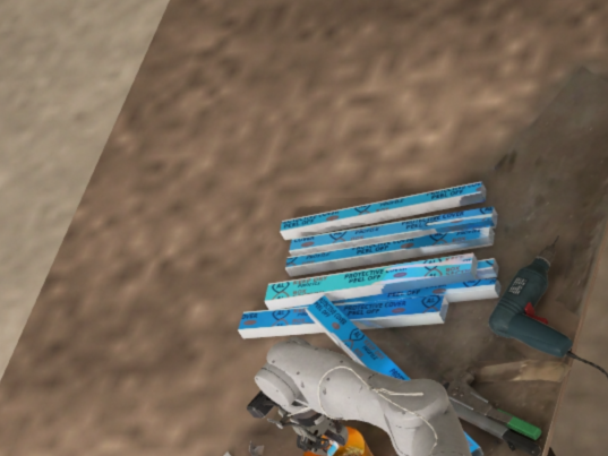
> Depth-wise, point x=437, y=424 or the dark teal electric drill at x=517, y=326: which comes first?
Point x=437, y=424.
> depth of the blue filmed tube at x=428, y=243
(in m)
About 4.57 m.
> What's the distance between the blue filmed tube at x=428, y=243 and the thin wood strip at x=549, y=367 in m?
About 0.42 m.
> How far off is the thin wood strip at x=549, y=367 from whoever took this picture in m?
About 4.27 m.
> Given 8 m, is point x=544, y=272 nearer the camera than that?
Yes.
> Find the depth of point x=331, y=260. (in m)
About 4.65 m.
